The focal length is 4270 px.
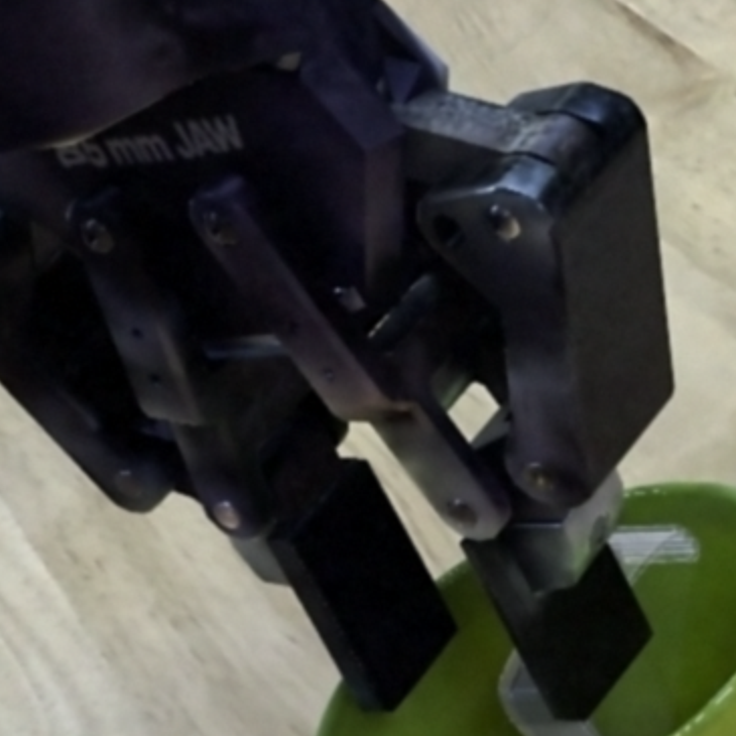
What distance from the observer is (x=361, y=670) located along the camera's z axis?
678 millimetres

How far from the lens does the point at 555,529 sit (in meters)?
0.63

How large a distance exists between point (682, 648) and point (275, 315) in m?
0.12

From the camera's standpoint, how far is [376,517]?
67.8 cm

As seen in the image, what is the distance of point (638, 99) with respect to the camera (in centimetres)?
104.9

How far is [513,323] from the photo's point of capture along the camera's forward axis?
597 mm

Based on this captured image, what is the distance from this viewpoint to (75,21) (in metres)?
0.58

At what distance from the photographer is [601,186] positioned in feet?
1.93

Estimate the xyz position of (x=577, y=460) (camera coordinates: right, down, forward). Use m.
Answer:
(0.030, 0.013, 0.609)

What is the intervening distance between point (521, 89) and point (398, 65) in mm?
486

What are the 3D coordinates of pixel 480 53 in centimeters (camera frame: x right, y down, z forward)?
(3.0, -8.2, 111.9)

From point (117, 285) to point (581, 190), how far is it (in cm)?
8.4

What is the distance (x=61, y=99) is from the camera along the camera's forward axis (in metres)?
0.59

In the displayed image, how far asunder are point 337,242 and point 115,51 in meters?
0.05

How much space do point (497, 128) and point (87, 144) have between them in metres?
0.07

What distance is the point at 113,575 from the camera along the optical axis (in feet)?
3.20

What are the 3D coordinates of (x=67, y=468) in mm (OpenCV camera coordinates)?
(-73, 24, 1034)
